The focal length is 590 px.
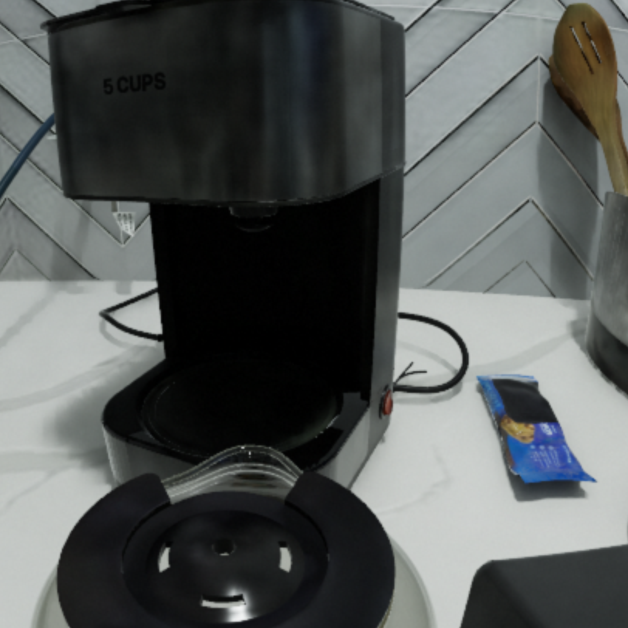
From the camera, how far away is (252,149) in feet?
0.674

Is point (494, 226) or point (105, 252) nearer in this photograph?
point (494, 226)

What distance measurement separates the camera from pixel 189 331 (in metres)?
0.381

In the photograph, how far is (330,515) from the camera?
16.4 cm

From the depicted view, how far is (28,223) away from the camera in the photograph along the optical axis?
2.123 feet

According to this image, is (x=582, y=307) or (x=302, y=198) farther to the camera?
(x=582, y=307)

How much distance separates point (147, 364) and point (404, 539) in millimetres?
269

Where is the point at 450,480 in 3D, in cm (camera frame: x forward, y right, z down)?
(33.3, 8.2, 9.7)

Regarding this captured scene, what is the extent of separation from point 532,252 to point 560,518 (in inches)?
14.49

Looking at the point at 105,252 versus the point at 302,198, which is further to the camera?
the point at 105,252

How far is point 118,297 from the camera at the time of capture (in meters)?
0.613

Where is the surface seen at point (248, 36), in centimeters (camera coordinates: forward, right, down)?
(19.0, -2.1, -9.7)

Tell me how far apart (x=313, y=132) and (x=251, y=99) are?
1.02 inches

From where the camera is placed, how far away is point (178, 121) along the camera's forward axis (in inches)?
8.22

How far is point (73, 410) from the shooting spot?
0.399 meters

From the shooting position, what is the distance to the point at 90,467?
337 millimetres

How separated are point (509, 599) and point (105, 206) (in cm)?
67.1
